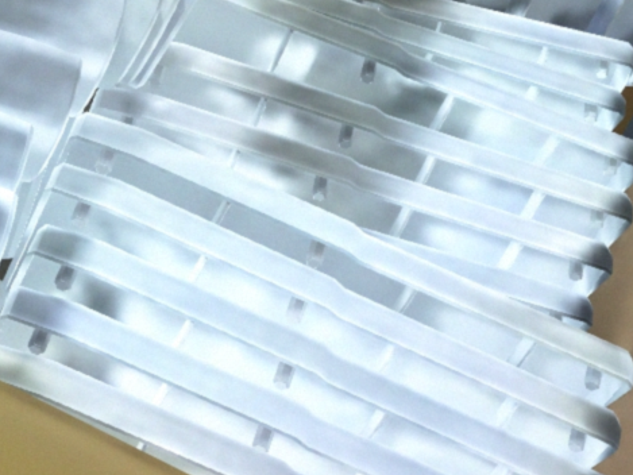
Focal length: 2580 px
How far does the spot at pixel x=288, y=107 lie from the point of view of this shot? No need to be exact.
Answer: 42 inches
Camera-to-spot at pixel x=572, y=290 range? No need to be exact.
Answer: 40 inches
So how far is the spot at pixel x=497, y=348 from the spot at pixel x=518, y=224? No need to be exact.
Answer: 4 inches
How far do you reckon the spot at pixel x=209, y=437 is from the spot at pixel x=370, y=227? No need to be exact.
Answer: 10 inches
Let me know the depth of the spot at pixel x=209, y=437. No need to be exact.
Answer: 33 inches
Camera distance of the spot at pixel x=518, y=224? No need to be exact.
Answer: 41 inches
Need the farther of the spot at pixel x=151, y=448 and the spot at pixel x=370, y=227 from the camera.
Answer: the spot at pixel x=370, y=227
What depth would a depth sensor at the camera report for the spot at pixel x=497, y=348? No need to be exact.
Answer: 37 inches
